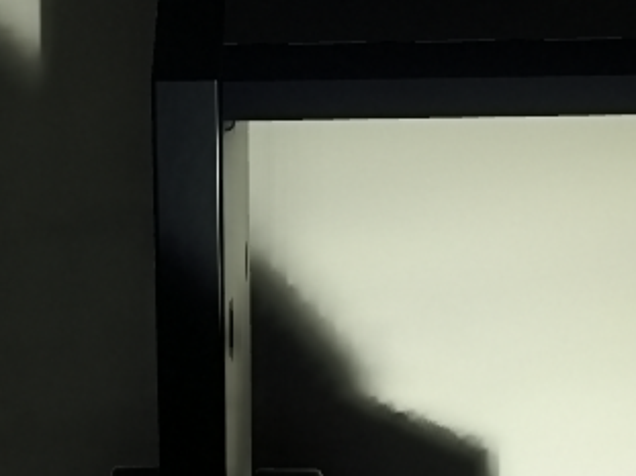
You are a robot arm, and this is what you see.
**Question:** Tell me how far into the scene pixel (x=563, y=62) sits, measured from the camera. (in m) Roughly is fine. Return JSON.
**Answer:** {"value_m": 0.11}

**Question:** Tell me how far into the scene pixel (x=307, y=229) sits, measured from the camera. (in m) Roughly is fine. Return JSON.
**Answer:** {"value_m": 0.17}

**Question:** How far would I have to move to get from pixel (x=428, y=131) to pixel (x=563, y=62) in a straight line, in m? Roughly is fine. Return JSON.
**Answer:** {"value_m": 0.07}

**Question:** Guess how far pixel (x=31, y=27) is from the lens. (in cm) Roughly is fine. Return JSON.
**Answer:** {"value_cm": 17}

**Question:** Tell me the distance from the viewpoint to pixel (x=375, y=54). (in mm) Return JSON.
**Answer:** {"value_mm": 108}

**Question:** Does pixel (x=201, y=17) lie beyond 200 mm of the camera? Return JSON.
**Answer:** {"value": false}

